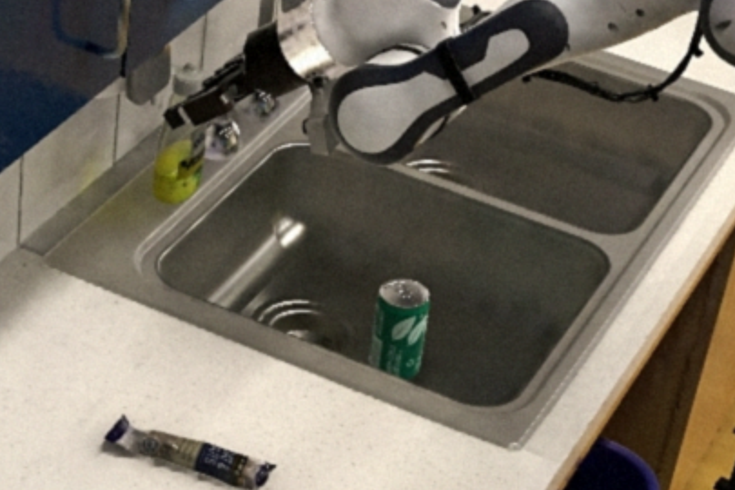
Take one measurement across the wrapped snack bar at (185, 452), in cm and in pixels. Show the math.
Actual size ≈ 15.9 cm
Opposite edges: (110, 428), (268, 480)
Apparent size = √((268 - 110)² + (480 - 428)²) = 166 px
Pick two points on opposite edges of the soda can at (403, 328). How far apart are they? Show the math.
Actual size ≈ 5.5 cm
Opposite edges: (374, 324), (424, 331)
Apparent size = √((424 - 374)² + (331 - 324)²) = 50 px
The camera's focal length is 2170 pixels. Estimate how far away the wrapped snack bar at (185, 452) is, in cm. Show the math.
Distance from the camera = focal length × actual size / apparent size = 2170 × 15.9 / 166 = 207.8 cm
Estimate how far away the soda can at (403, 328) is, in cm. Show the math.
Distance from the camera = focal length × actual size / apparent size = 2170 × 5.5 / 50 = 238.7 cm
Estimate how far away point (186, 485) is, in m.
2.045
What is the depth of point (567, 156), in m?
2.831
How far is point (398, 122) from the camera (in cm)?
207.5
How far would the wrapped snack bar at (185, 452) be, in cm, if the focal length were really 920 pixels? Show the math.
Distance from the camera = focal length × actual size / apparent size = 920 × 15.9 / 166 = 88.1 cm
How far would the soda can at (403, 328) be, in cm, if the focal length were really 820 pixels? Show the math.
Distance from the camera = focal length × actual size / apparent size = 820 × 5.5 / 50 = 90.2 cm
